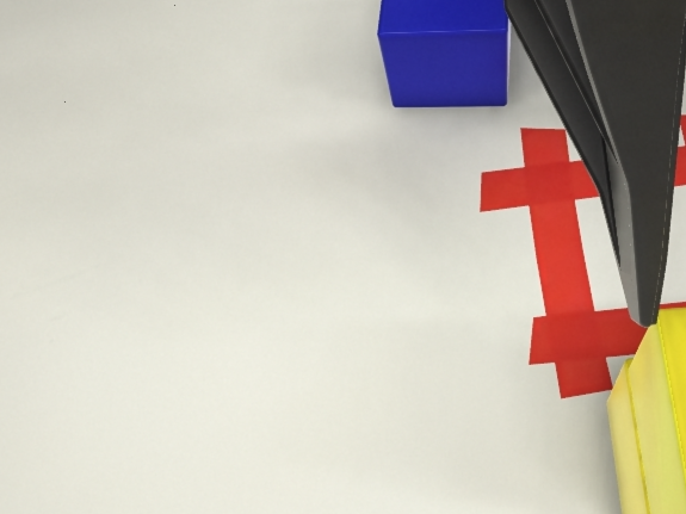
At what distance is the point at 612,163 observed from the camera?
0.158 m

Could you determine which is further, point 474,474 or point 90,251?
point 90,251

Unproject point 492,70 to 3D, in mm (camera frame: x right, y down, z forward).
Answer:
(60, -75, 316)

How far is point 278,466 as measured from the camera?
29.0 cm

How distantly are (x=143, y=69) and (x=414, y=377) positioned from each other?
206mm

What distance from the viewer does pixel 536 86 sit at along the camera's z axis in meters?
0.339

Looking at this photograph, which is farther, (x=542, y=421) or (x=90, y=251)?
(x=90, y=251)

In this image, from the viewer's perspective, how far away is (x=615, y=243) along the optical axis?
16.5 cm

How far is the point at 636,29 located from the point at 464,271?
202 millimetres

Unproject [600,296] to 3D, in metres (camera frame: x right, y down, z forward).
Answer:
(0.097, 0.015, 0.294)

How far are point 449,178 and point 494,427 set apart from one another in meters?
0.106

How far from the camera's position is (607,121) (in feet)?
0.405

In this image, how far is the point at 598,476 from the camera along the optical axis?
26.7cm

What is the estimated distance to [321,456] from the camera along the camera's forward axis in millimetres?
288

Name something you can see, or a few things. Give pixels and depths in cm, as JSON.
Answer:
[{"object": "blue block", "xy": [450, 20], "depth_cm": 30.0}]

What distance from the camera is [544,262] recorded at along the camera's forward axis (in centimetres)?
30.4

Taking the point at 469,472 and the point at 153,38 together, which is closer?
the point at 469,472

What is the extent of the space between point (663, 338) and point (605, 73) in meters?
0.090
